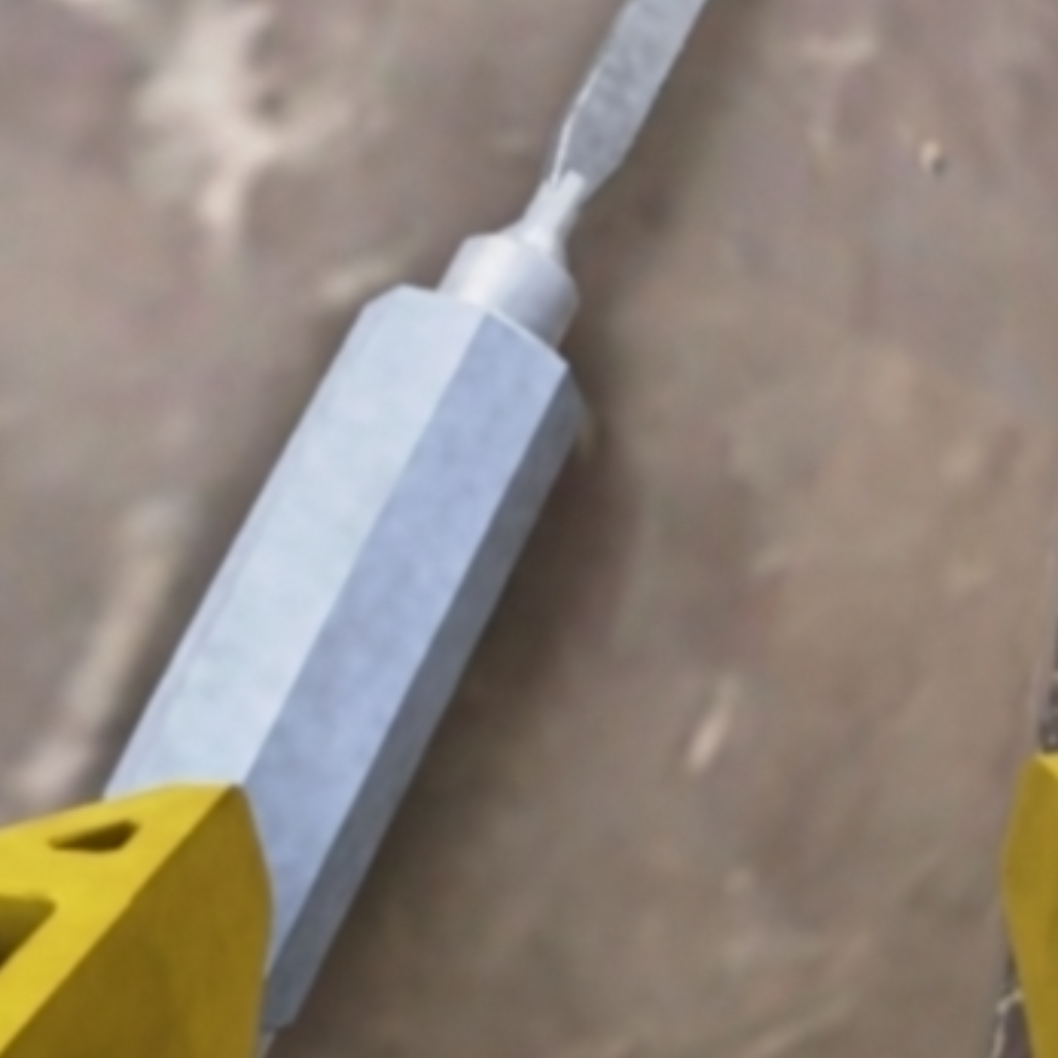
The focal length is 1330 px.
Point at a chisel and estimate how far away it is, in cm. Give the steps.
Pixel: (471, 391)
Edge pixels: (330, 369), (554, 477)
Apparent size = sqrt((554 - 330)**2 + (477 - 369)**2) = 249 px
Actual size ~ 3.0 cm
Distance from the camera = focal length * actual size / apparent size = 1330 * 3.0 / 249 = 16.0 cm
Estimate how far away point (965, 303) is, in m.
0.235
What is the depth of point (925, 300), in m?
0.230
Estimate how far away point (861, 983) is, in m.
0.205
